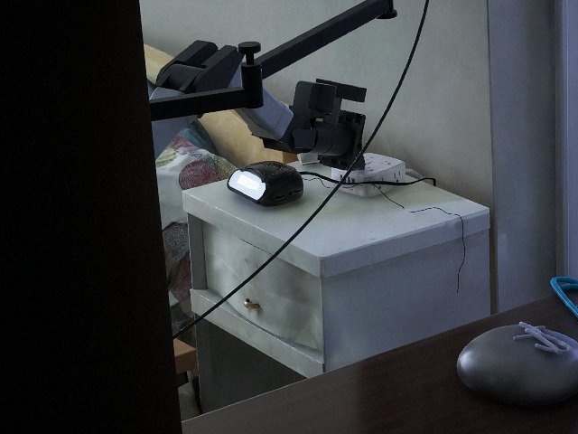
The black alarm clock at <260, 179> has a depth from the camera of 11.5 ft.
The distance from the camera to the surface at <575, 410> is 8.0 ft.
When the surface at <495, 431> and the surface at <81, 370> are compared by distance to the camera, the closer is the surface at <81, 370>.
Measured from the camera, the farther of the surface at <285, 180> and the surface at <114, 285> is the surface at <285, 180>.
